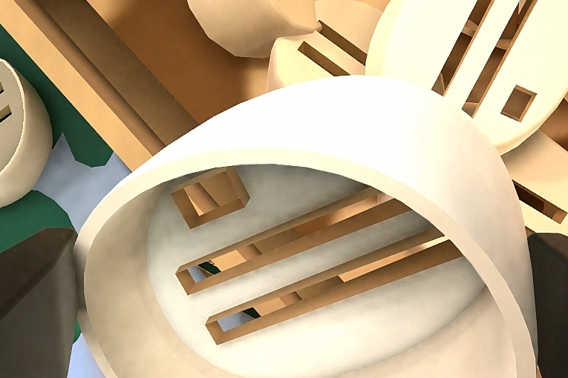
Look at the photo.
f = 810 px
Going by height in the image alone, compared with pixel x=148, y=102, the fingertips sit lower.
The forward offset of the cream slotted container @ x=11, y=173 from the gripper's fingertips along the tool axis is 215 millimetres.
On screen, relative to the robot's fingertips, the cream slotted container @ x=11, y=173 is higher.
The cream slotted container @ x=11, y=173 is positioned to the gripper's left.
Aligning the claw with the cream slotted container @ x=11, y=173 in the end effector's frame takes 97 millimetres to the left and 78 millimetres down.
